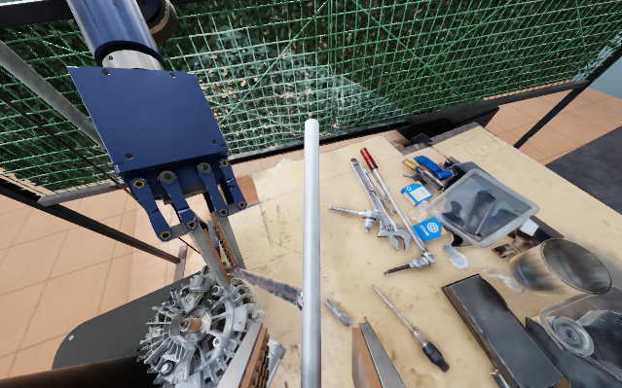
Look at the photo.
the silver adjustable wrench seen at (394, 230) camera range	39.9 cm
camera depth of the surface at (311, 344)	6.6 cm
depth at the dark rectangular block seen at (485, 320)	27.4 cm
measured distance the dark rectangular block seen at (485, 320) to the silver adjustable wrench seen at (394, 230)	18.0 cm
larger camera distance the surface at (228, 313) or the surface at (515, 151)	the surface at (515, 151)
